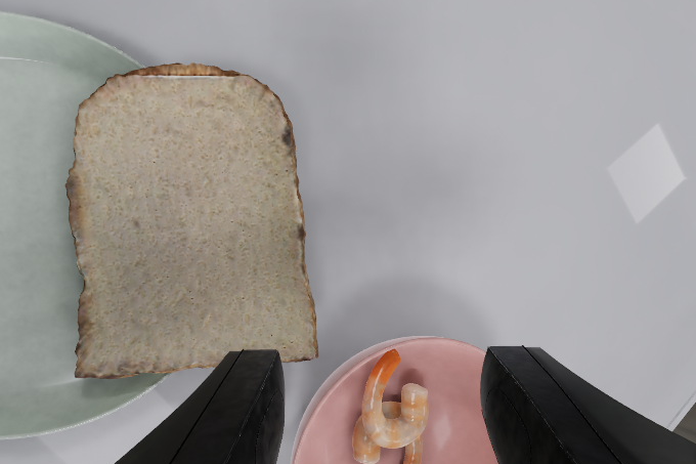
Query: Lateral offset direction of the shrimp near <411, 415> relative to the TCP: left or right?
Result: Right for the shrimp near <411, 415>.
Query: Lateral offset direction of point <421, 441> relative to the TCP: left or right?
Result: Right for point <421, 441>.
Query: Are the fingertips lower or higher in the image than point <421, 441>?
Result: In the image, the fingertips appear higher than point <421, 441>.
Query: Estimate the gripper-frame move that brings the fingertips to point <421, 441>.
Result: In the end effector's own frame, reaching point <421, 441> takes a move of 2.9 centimetres to the right, 12.0 centimetres down and 10.3 centimetres forward.
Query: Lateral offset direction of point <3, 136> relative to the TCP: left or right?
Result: Left for point <3, 136>.
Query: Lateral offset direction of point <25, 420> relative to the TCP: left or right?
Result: Left for point <25, 420>.
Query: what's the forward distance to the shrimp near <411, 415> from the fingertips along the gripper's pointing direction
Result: 9.6 centimetres from the fingertips.
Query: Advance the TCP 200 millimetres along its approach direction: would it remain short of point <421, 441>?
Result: No
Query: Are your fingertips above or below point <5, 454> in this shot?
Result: In the shot, the fingertips are above point <5, 454>.
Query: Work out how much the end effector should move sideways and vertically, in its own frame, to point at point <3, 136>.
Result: Move the gripper 16.7 centimetres to the left and 5.1 centimetres up.
